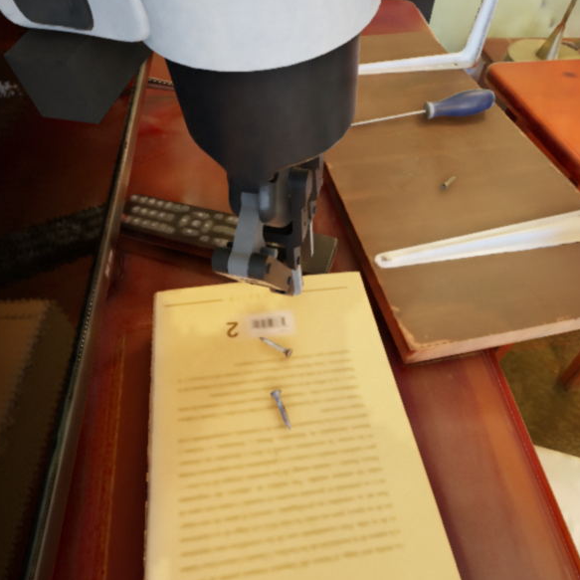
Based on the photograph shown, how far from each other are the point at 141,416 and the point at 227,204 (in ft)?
0.74

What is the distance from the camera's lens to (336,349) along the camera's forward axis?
0.31 meters

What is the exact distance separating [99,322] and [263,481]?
0.15 meters

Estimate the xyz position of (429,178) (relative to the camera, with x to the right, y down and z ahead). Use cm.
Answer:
(14.0, -11.3, 45.6)

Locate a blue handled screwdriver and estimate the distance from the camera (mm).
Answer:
(470, 100), 504 mm

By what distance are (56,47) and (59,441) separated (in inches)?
7.47

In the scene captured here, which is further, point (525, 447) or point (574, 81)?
point (574, 81)

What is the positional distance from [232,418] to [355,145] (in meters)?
0.33

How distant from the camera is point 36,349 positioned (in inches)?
8.98

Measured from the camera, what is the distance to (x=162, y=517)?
0.24 m

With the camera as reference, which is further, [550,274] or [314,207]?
[550,274]

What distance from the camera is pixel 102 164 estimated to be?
348 mm

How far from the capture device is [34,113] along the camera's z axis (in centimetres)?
24.3

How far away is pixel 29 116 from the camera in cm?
23.7

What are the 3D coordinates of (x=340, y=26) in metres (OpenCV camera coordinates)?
(0.015, -0.079, 0.135)

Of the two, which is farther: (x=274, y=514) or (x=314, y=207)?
(x=314, y=207)

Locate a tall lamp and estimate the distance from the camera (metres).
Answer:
(546, 53), 0.990 metres

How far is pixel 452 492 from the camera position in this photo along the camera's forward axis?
0.29m

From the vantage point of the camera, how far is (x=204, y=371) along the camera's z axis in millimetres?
293
